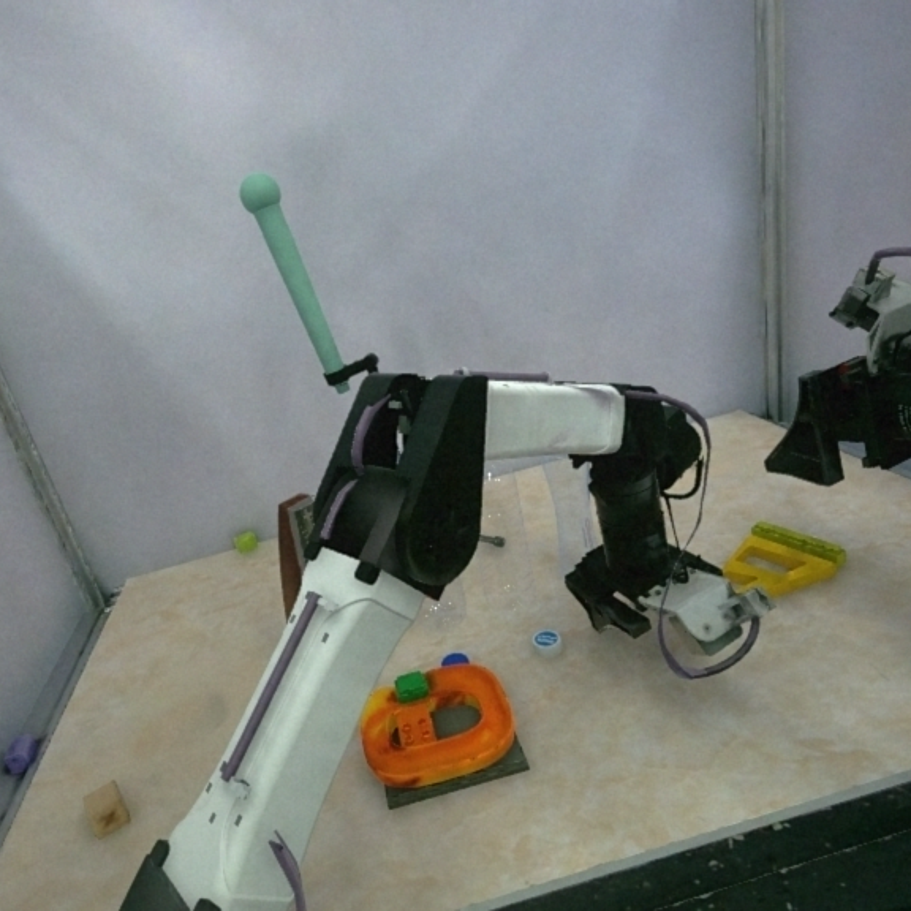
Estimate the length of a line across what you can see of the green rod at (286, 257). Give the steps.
True size ≈ 25.5 cm
Opposite edges: (242, 180), (354, 374)
Size in the image = sqrt((354 - 242)^2 + (374 - 180)^2) = 224 px
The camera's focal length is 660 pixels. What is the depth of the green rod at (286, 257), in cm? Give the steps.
Depth = focal length * true size / size in the image = 660 * 25.5 / 224 = 75.1 cm
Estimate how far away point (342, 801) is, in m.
0.592
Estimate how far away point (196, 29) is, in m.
0.879
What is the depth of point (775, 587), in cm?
69.8
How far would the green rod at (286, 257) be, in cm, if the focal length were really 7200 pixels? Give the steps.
Depth = focal length * true size / size in the image = 7200 * 25.5 / 224 = 819.6 cm
